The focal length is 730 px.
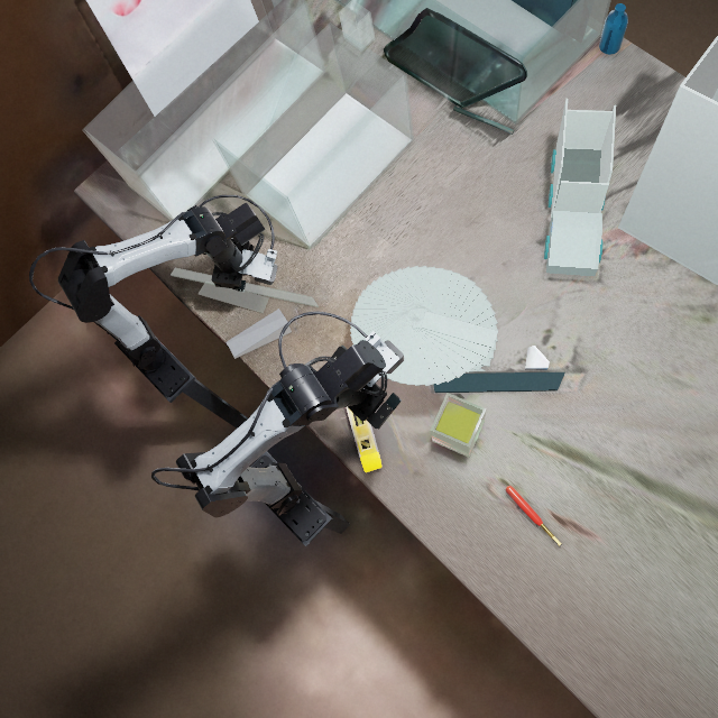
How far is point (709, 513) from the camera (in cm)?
146.0

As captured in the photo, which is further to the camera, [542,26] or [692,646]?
[542,26]

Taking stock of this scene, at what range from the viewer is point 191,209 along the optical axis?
1.41 metres

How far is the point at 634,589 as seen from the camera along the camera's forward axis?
143.8cm

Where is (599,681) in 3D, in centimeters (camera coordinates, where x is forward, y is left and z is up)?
(140.0, -45.9, -61.5)

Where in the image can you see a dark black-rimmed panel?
(485, 74)

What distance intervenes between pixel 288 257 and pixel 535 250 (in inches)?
22.64

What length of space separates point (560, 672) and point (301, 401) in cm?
79.6

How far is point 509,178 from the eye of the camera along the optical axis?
1.73m

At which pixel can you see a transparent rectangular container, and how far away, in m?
[329, 160], 1.550 m

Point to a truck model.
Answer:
(568, 242)

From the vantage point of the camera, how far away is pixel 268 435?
1096 millimetres

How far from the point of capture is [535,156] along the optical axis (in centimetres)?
173.9

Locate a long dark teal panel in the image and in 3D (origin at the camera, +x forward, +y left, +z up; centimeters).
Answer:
(469, 384), at (159.0, -23.9, -5.5)

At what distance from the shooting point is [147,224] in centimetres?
182.9

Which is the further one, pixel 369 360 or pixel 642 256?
pixel 642 256

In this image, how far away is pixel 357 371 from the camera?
3.619ft

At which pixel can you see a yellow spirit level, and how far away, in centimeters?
(369, 458), 156.7 centimeters

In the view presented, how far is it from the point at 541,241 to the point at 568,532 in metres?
0.65

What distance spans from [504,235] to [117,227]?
954 mm

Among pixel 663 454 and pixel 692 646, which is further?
pixel 663 454

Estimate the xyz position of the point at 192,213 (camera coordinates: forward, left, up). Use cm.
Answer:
(139.3, 31.6, 27.6)
